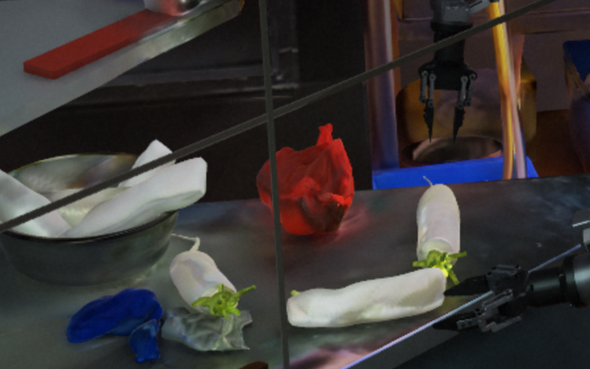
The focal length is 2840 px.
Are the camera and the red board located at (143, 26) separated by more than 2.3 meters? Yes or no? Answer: Yes.
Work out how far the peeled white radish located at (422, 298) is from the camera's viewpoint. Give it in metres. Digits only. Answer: 4.07
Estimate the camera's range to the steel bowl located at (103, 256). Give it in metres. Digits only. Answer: 4.17
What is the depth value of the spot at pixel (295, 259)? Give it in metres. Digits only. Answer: 4.29
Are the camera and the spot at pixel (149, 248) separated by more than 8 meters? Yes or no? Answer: No.
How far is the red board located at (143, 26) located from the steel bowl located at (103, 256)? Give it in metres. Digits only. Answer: 0.34
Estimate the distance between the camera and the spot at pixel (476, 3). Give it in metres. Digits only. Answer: 4.47
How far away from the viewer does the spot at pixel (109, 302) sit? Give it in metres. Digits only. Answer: 4.13
